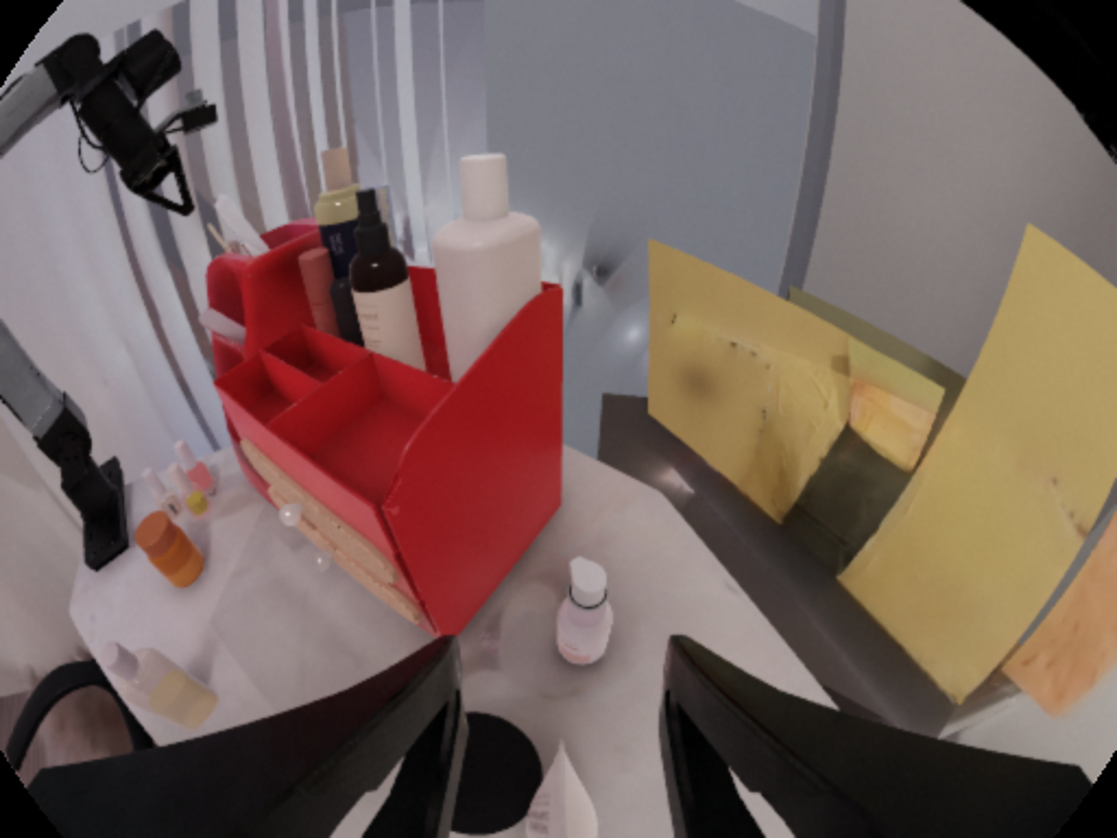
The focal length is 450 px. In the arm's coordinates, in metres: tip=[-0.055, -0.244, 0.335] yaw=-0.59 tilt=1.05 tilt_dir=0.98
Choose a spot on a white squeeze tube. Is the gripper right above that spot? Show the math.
White squeeze tube: at (570, 821)
Spot straight below the gripper: (558, 769)
Error right in the picture: about 0.003 m
Error up in the picture: about -0.035 m
Picture right, in the arm's axes = (cos(yaw), sin(yaw)) = (cos(-0.59), sin(-0.59)) = (0.831, -0.556)
Picture up, in the arm's axes = (-sin(yaw), cos(yaw)) = (0.556, 0.831)
Move = error right * picture right + error up * picture up = 0.003 * (0.831, -0.556) + (-0.035) * (0.556, 0.831) = (-0.017, -0.031) m
Target = tip + move = (-0.055, -0.244) + (-0.017, -0.031) = (-0.072, -0.275) m
Length of the move = sqrt((-0.017)^2 + (-0.031)^2) = 0.035 m
Lined up (within 0.02 m)? 0.035 >= 0.02, so no
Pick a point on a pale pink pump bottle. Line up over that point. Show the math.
Pale pink pump bottle: at (585, 640)
Spot straight below the gripper: (558, 769)
Error right in the picture: about 0.016 m
Error up in the picture: about 0.082 m
Picture right, in the arm's axes = (cos(yaw), sin(yaw)) = (cos(-0.59), sin(-0.59)) = (0.831, -0.556)
Picture up, in the arm's axes = (-sin(yaw), cos(yaw)) = (0.556, 0.831)
Move = error right * picture right + error up * picture up = 0.016 * (0.831, -0.556) + 0.082 * (0.556, 0.831) = (0.059, 0.059) m
Target = tip + move = (-0.055, -0.244) + (0.059, 0.059) = (0.004, -0.185) m
Length of the move = sqrt(0.059^2 + 0.059^2) = 0.083 m
Lined up before moving (within 0.02 m)? 0.083 >= 0.02, so no
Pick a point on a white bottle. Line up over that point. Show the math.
White bottle: at (509, 276)
Spot straight below the gripper: (558, 769)
Error right in the picture: about -0.028 m
Error up in the picture: about 0.198 m
Picture right, in the arm's axes = (cos(yaw), sin(yaw)) = (cos(-0.59), sin(-0.59)) = (0.831, -0.556)
Picture up, in the arm's axes = (-sin(yaw), cos(yaw)) = (0.556, 0.831)
Move = error right * picture right + error up * picture up = -0.028 * (0.831, -0.556) + 0.198 * (0.556, 0.831) = (0.087, 0.180) m
Target = tip + move = (-0.055, -0.244) + (0.087, 0.180) = (0.032, -0.064) m
Length of the move = sqrt(0.087^2 + 0.180^2) = 0.200 m
Lined up before moving (within 0.02 m)? 0.200 >= 0.02, so no
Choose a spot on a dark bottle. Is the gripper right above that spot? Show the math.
Dark bottle: at (391, 293)
Spot straight below the gripper: (558, 769)
Error right in the picture: about -0.113 m
Error up in the picture: about 0.235 m
Picture right, in the arm's axes = (cos(yaw), sin(yaw)) = (cos(-0.59), sin(-0.59)) = (0.831, -0.556)
Picture up, in the arm's axes = (-sin(yaw), cos(yaw)) = (0.556, 0.831)
Move = error right * picture right + error up * picture up = -0.113 * (0.831, -0.556) + 0.235 * (0.556, 0.831) = (0.037, 0.258) m
Target = tip + move = (-0.055, -0.244) + (0.037, 0.258) = (-0.018, 0.014) m
Length of the move = sqrt(0.037^2 + 0.258^2) = 0.261 m
Lined up (within 0.02 m)? 0.261 >= 0.02, so no
